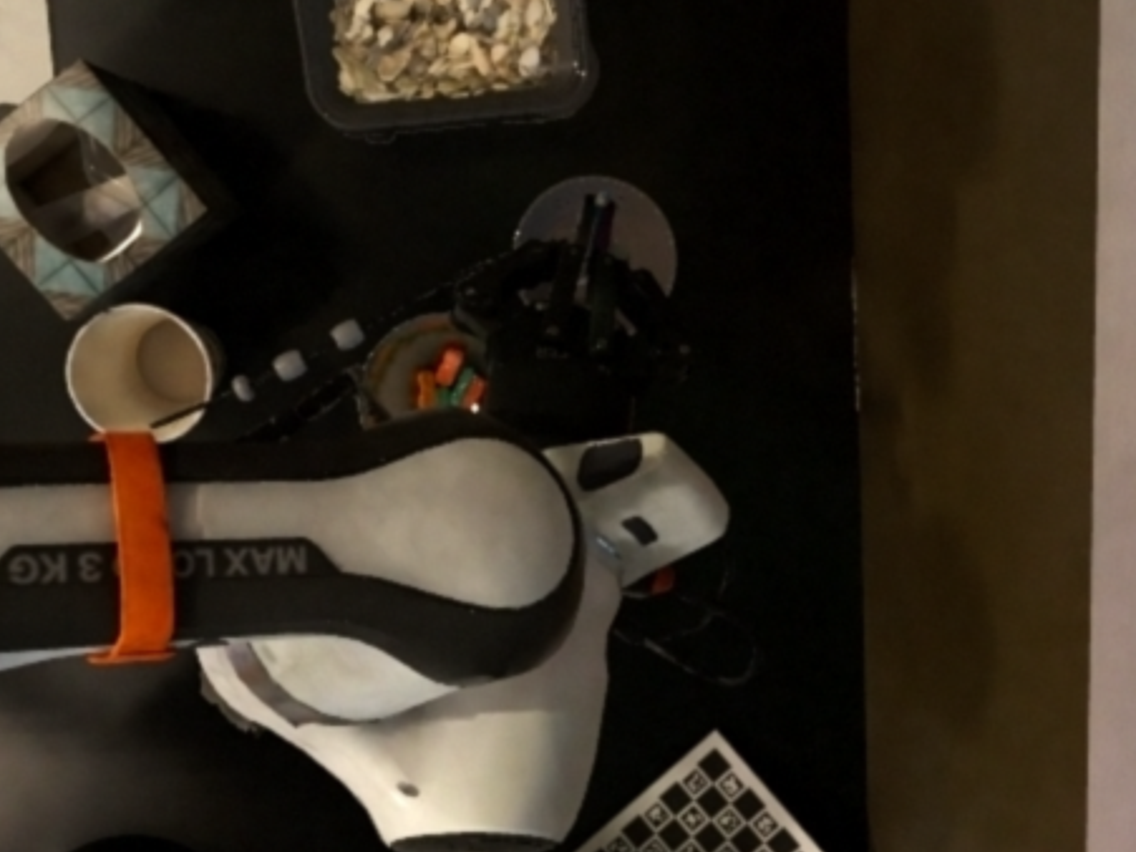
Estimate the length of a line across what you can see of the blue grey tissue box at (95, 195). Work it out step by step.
Real size ≈ 15.0 cm
Edge pixels: (20, 104), (162, 277)
Size in the image = √((162 − 20)² + (277 − 104)²) = 224 px
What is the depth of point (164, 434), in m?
0.855
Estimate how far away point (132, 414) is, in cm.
88.7
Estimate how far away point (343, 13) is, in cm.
88.0
